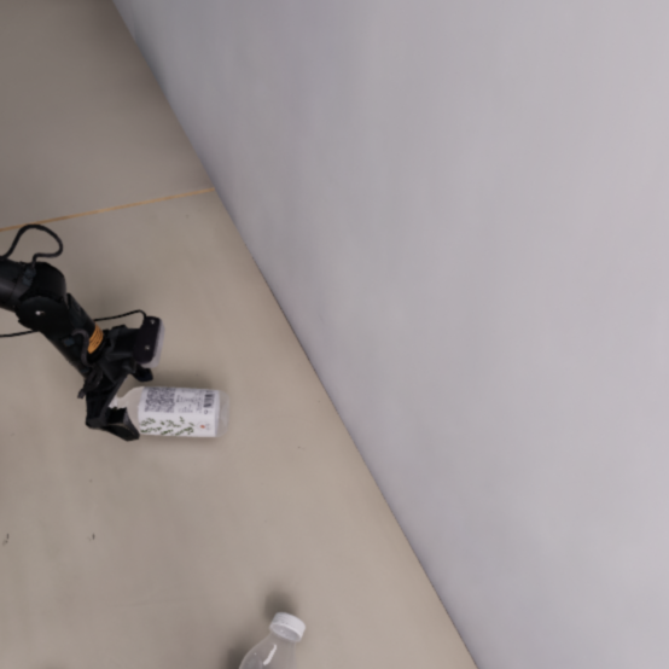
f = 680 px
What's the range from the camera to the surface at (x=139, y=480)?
95.9 centimetres.
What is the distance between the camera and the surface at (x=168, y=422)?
97.3 centimetres.
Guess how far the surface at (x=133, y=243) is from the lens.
128.8 centimetres.
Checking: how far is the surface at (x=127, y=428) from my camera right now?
92.2 centimetres.
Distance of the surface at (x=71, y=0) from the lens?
190.2 centimetres.
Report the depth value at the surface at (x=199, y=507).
94.0 centimetres.
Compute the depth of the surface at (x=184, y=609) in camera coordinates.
84.3 centimetres.
